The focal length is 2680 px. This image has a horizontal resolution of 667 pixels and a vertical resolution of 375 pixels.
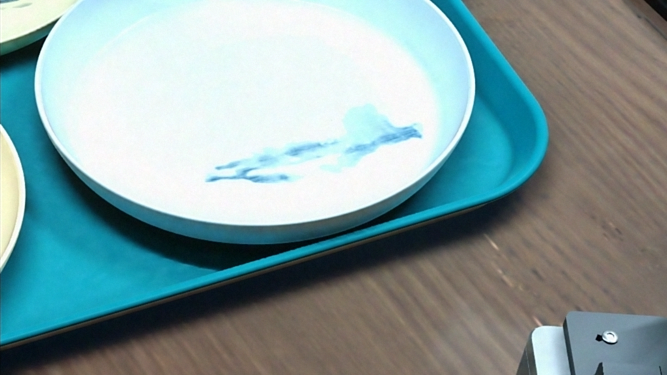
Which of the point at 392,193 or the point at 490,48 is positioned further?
the point at 490,48

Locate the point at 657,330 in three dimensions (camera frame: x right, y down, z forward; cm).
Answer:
(10.6, 4.7, 87.2)

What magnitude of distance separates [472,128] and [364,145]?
5.2 centimetres

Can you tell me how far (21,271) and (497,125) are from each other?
0.22m

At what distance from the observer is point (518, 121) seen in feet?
3.72

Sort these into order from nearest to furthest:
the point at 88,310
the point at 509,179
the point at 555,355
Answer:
the point at 555,355
the point at 88,310
the point at 509,179

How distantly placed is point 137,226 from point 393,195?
106 millimetres

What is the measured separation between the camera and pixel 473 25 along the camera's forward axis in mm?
1167

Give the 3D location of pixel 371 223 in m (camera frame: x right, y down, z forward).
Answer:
(0.016, 0.015, 1.095)

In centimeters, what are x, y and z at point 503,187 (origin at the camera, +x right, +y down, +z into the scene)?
(6.9, 0.0, 109.1)

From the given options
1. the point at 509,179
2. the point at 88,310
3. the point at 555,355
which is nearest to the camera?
the point at 555,355

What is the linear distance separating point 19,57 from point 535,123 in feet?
0.74

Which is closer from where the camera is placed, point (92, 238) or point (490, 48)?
point (92, 238)

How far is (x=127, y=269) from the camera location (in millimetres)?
1071

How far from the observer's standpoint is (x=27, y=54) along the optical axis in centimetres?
116.6

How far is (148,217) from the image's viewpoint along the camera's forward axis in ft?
3.50

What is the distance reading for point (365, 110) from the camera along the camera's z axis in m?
1.14

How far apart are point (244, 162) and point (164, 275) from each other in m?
0.07

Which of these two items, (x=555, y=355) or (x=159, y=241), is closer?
(x=555, y=355)

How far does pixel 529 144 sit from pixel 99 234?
0.18 m

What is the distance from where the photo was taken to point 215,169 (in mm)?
1104

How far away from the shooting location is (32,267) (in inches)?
42.11

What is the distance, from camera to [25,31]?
3.760 feet
